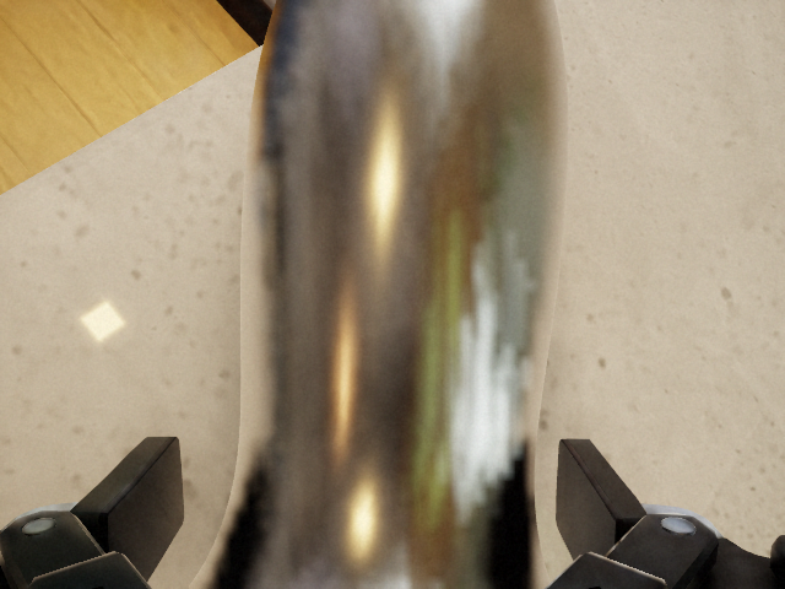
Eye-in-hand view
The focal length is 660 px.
Query: gripper axis vs the spot at x=19, y=249: inside 5 centimetres? Write 1 for yes and 0 for no.
Result: 0
Query: gripper axis vs the spot at x=638, y=369: inside 4 centimetres? Write 1 for yes and 0 for no.
Result: 0
Query: For the fingers to point straight at the spot at x=689, y=210, how much horizontal and vertical travel is needed?
Result: That's 11.3 centimetres right and 5.5 centimetres up.
